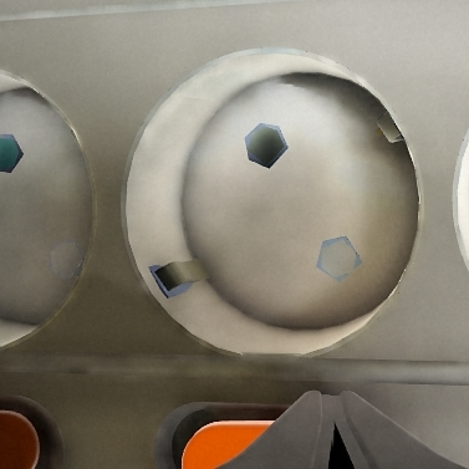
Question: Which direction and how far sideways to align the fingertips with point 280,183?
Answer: 0.006 metres left.

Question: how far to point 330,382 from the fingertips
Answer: 0.008 metres.

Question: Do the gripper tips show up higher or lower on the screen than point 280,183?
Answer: Lower.

